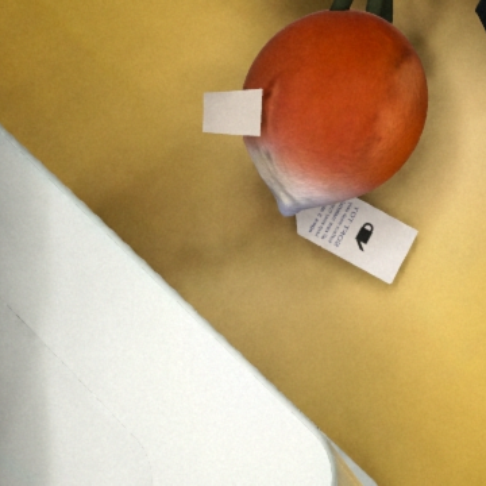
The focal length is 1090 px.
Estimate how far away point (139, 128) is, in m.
0.49
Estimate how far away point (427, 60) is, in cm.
48.1
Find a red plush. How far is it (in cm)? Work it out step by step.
Position in the image: (339, 89)
Edges: (278, 206), (423, 70)
Size in the image = sqrt((423 - 278)^2 + (206 - 70)^2) = 199 px
True size: about 7.9 cm
Depth = focal length * true size / size in the image = 1090 * 7.9 / 199 = 43.3 cm
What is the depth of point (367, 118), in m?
0.40
